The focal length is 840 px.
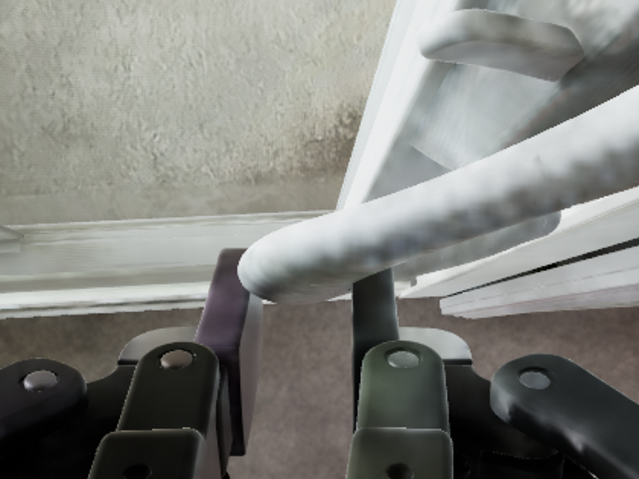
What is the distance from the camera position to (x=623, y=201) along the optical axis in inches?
14.18

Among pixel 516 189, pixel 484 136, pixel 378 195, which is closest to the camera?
pixel 516 189

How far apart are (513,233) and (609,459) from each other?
4.73 inches

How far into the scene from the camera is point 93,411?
120mm

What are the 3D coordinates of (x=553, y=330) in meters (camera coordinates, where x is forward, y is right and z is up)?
(1.176, 0.330, -0.129)

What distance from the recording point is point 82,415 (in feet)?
0.390

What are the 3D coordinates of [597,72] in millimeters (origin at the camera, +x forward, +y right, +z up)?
(140, 47, 28)

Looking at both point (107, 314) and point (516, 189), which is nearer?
point (516, 189)

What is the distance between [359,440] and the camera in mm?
98

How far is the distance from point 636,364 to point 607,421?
3.785ft

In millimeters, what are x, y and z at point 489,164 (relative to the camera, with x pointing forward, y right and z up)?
(88, 18, 8)

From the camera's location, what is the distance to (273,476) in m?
1.147

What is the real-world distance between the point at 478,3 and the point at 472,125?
0.055m

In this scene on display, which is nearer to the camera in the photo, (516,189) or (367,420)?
(516,189)

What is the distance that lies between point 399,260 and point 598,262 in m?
0.471

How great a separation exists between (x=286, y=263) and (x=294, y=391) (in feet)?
3.504

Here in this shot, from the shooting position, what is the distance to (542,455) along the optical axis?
114 mm

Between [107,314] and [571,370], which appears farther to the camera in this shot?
[107,314]

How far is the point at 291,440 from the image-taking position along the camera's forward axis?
45.40 inches

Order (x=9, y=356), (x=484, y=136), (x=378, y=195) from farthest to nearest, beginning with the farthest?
(x=9, y=356), (x=378, y=195), (x=484, y=136)

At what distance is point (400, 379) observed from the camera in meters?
0.117

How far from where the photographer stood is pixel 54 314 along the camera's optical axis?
1.138 m

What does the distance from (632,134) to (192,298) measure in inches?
43.31
